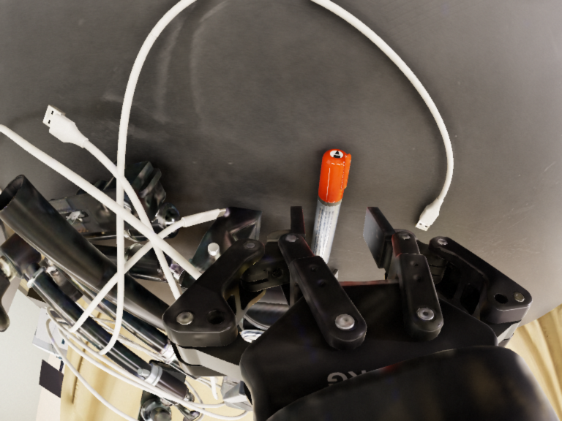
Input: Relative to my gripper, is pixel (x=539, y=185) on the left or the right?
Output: right
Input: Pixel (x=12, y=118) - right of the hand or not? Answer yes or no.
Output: No
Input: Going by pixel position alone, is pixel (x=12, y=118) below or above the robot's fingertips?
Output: Above
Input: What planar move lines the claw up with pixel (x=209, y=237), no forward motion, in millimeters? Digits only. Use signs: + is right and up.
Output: -86, -26
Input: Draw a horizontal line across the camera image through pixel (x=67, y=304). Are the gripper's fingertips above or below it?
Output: Above
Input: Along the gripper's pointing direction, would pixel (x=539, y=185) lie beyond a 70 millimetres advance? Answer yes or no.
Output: No
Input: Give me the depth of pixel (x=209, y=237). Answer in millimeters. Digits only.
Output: 200
